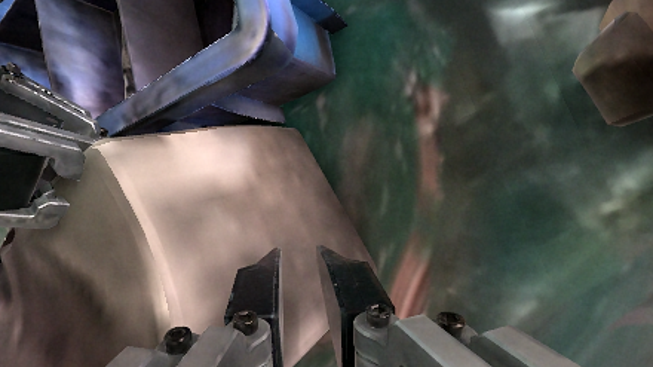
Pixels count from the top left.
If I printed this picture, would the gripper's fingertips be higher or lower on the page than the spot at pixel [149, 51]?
lower
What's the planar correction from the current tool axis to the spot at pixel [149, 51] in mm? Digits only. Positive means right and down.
-94, -95
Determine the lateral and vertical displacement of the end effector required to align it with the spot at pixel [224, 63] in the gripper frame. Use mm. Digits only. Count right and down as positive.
-31, -75
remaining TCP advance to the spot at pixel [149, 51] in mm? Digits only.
118
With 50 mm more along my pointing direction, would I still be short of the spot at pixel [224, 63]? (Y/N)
N
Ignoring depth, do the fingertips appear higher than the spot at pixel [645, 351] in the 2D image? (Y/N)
Y
